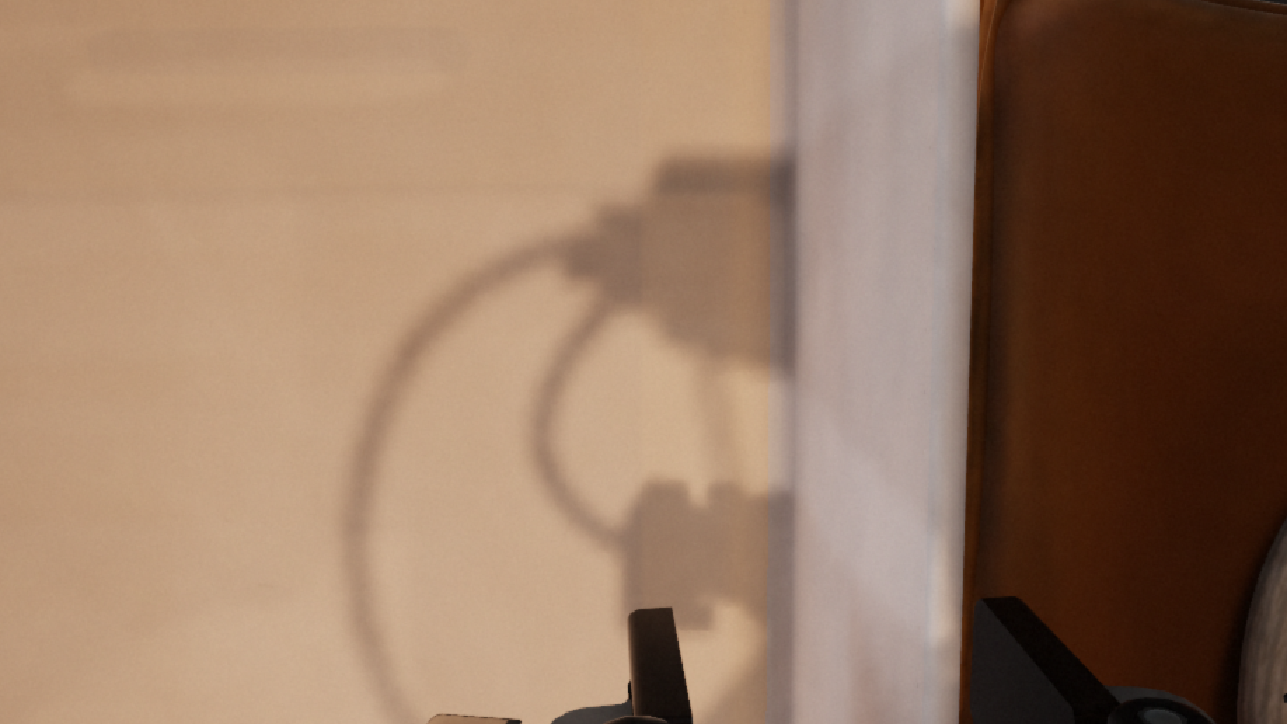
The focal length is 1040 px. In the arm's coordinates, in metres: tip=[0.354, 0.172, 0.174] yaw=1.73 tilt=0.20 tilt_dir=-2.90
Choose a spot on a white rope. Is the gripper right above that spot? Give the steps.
White rope: at (1282, 644)
Going straight down, the gripper lands at: (749, 544)
Offset right in the picture ≈ 0.149 m
Offset up in the picture ≈ -0.033 m
Picture right, in the arm's axes = (cos(yaw), sin(yaw)) = (cos(1.73), sin(1.73)) = (-0.159, 0.987)
Picture up, in the arm's axes = (-sin(yaw), cos(yaw)) = (-0.987, -0.159)
Move = offset right × picture right + offset up × picture up = 0.149 × (-0.159, 0.987) + (-0.033) × (-0.987, -0.159) = (0.009, 0.152) m
Goal = tip + move = (0.354, 0.172) + (0.009, 0.152) = (0.363, 0.324) m
Length of the move = √(0.009² + 0.152²) = 0.152 m
Lined up (within 0.02 m)? 0.152 ≥ 0.02, so no
